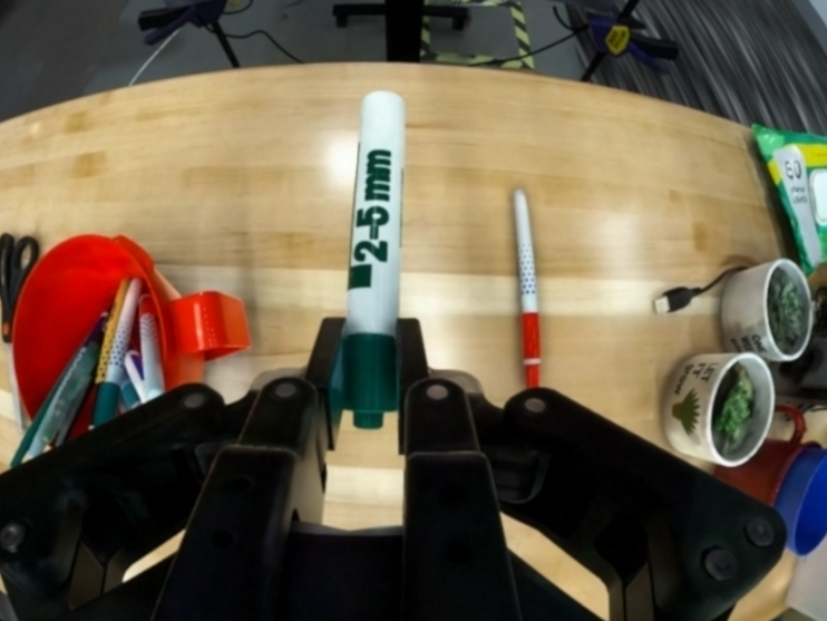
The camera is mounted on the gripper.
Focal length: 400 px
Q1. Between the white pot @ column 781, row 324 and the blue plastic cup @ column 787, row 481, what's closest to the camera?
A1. the blue plastic cup

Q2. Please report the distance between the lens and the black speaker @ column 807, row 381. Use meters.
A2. 0.190m

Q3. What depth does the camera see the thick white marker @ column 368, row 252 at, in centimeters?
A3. 12.2cm

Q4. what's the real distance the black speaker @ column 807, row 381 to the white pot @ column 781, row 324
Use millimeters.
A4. 69mm

